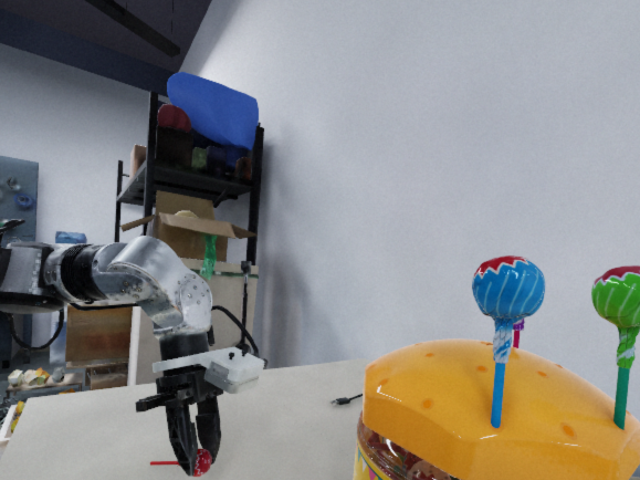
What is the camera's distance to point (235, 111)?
1.629 m

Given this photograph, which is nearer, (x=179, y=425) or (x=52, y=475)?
(x=179, y=425)

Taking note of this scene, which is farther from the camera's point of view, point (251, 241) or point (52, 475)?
point (251, 241)

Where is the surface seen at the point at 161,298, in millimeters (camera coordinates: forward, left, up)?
(334, 162, -67)

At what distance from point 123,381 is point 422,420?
5.253ft

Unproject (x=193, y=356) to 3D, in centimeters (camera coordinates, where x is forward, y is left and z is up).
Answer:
(31.6, 12.6, -12.3)

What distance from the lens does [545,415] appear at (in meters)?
0.134

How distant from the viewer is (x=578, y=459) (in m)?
0.122

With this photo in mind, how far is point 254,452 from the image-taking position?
424 mm

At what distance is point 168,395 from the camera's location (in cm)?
32.6

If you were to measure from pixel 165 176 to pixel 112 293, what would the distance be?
1390mm

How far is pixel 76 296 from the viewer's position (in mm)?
344

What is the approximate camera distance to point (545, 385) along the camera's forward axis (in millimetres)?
151

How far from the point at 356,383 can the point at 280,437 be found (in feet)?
1.027

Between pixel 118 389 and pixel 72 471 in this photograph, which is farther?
pixel 118 389

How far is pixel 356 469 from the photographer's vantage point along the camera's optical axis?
0.608 ft

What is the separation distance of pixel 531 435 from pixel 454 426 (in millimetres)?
29
